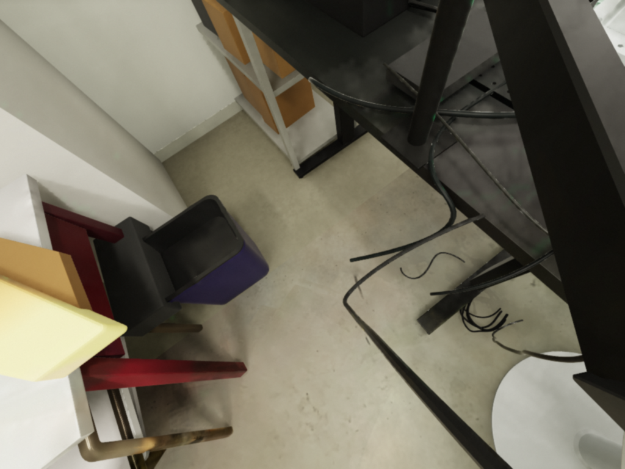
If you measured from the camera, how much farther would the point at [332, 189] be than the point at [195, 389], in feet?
0.9 feet.

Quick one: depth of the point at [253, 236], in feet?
4.4 feet.

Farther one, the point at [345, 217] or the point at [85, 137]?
The point at [345, 217].

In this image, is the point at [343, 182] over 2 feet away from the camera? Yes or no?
Yes.

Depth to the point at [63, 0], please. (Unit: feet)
3.1 feet.

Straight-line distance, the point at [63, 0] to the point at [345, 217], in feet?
4.7 feet.

